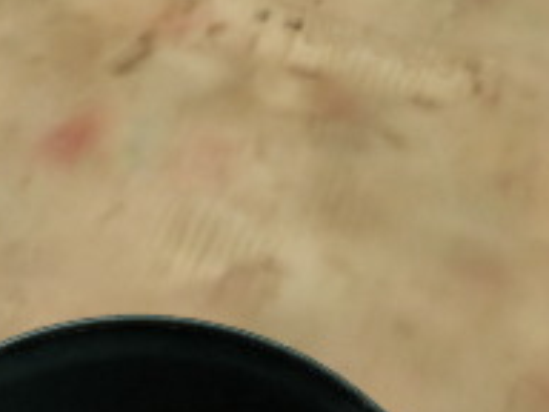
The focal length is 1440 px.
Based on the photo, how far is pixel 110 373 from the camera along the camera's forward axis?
0.219 m

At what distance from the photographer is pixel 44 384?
0.216 meters

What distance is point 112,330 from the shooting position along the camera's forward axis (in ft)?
0.702

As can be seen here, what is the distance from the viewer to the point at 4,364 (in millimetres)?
210

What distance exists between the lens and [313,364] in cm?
20.7

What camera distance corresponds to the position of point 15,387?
8.38 inches
